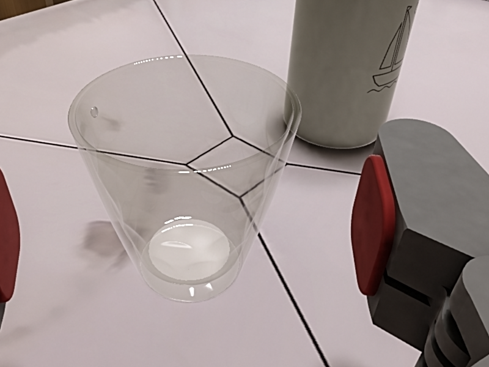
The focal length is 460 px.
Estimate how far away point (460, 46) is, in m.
0.406
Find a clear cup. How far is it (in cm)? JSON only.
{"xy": [183, 201], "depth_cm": 14.6}
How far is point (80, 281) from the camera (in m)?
0.215
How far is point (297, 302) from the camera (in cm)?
20.1
